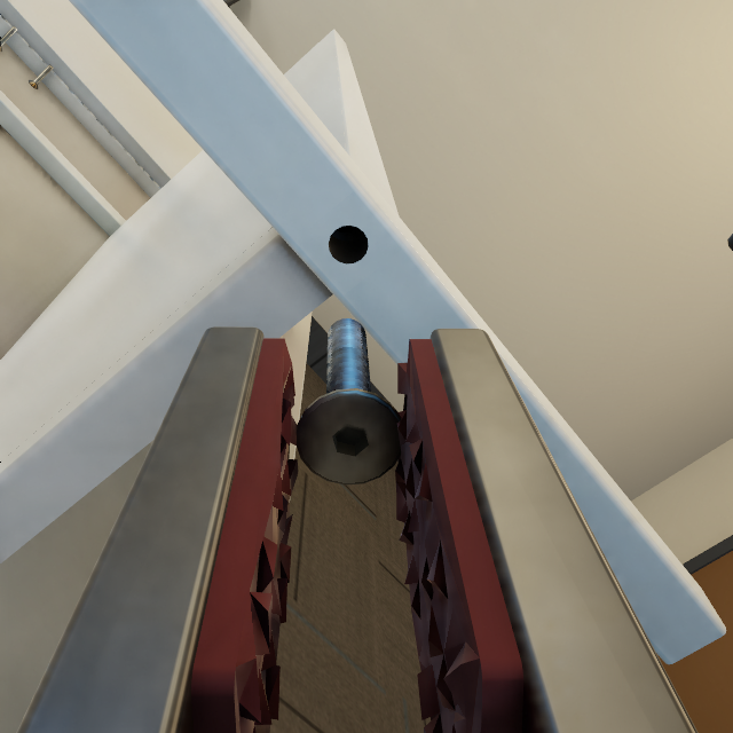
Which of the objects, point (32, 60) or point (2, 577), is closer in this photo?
point (2, 577)

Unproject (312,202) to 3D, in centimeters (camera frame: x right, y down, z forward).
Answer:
(-0.9, -2.6, 11.9)

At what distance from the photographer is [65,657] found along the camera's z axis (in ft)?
0.114

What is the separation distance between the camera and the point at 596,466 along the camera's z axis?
0.487 feet

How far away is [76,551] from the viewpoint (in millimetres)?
382

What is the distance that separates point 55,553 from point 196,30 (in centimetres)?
32.3

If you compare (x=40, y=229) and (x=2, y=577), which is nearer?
(x=2, y=577)

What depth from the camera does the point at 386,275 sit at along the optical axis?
12.5cm

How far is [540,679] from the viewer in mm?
34

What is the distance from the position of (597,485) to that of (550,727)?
119 millimetres

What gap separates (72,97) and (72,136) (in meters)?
0.052

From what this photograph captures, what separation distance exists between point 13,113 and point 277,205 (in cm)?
56.7

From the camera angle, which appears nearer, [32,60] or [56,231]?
[56,231]

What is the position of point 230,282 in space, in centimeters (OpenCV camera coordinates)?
(-2.3, -1.4, 13.1)

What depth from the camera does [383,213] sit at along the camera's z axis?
12.1cm

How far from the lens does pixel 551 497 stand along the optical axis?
0.154 ft

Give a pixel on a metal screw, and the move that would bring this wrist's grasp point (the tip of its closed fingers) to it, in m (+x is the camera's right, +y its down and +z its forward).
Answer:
[339, 436], offset (-0.001, 0.002, -0.001)

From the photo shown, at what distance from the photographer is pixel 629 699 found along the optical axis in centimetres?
3.3
